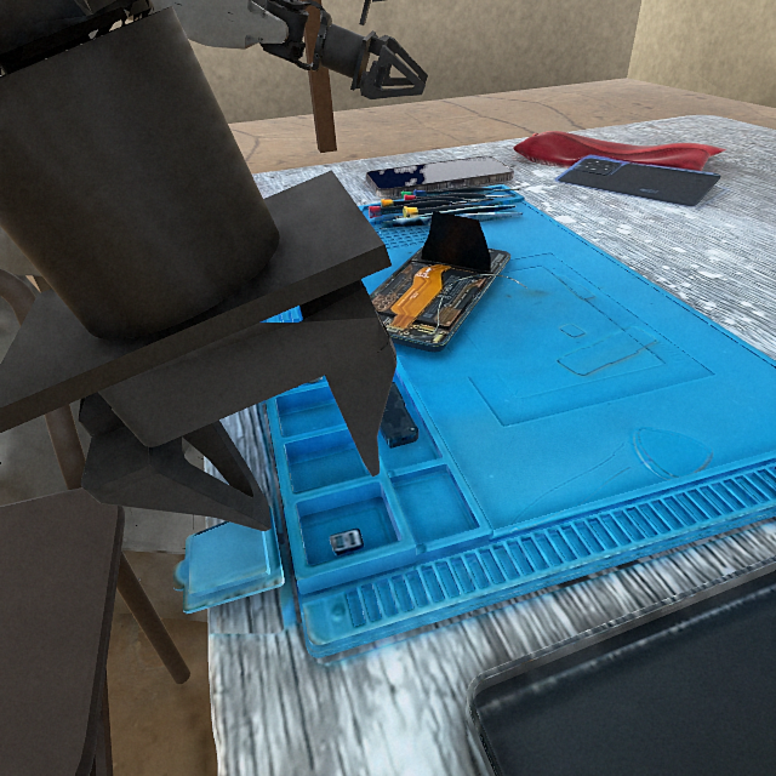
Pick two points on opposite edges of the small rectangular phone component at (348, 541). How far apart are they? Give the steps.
Real size ≈ 1.4 cm
Opposite edges: (331, 546), (362, 537)
Apparent size = √((362 − 331)² + (546 − 537)²) = 32 px
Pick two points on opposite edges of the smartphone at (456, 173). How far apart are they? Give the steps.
Real size ≈ 17.5 cm
Opposite edges: (370, 185), (509, 167)
Apparent size = √((509 − 370)² + (185 − 167)²) = 140 px
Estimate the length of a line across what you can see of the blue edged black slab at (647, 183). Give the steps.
Real size ≈ 16.0 cm
Opposite edges: (562, 172), (706, 192)
Apparent size = √((706 − 562)² + (192 − 172)²) = 145 px
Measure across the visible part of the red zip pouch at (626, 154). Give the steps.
Real size ≈ 22.4 cm
Opposite edges: (516, 145), (706, 162)
Apparent size = √((706 − 516)² + (162 − 145)²) = 191 px
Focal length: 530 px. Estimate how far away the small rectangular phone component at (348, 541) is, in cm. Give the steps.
Depth = focal length × real size / apparent size = 530 × 1.4 / 32 = 23.2 cm
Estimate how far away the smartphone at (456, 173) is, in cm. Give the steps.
Depth = focal length × real size / apparent size = 530 × 17.5 / 140 = 66.2 cm
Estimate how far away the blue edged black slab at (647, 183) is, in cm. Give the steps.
Depth = focal length × real size / apparent size = 530 × 16.0 / 145 = 58.5 cm
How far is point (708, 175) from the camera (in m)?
0.581
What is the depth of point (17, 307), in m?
0.566
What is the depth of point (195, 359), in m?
0.129
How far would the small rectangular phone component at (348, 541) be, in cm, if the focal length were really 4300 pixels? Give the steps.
Depth = focal length × real size / apparent size = 4300 × 1.4 / 32 = 188.1 cm
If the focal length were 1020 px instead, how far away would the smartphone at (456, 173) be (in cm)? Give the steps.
Depth = focal length × real size / apparent size = 1020 × 17.5 / 140 = 127.5 cm
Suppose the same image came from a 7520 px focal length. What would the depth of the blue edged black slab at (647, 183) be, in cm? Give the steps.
Depth = focal length × real size / apparent size = 7520 × 16.0 / 145 = 829.8 cm
